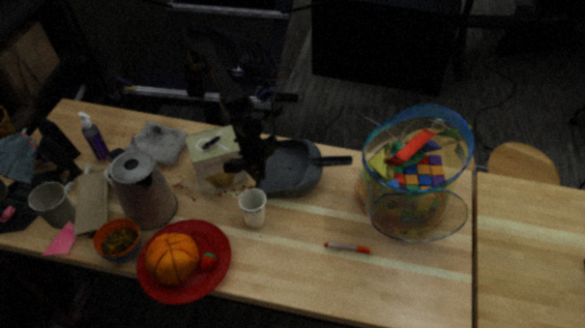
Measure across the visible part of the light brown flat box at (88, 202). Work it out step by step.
Physical size: about 9.3 cm
Opposite edges: (76, 201), (107, 204)
Size in pixels = sqrt((107 - 76)^2 + (204 - 201)^2) = 31 px
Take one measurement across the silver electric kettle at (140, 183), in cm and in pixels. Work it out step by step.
Physical size: about 25.1 cm
Opposite edges: (127, 151), (158, 227)
Size in pixels = sqrt((158 - 127)^2 + (227 - 151)^2) = 82 px
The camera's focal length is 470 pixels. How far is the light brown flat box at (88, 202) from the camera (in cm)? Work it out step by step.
Depth = focal length * physical size / size in pixels = 470 * 9.3 / 31 = 141.0 cm
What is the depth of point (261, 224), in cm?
142.6
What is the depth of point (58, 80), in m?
2.15
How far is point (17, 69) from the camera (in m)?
1.99
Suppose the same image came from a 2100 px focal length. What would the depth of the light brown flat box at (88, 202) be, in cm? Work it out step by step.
Depth = focal length * physical size / size in pixels = 2100 * 9.3 / 31 = 630.0 cm
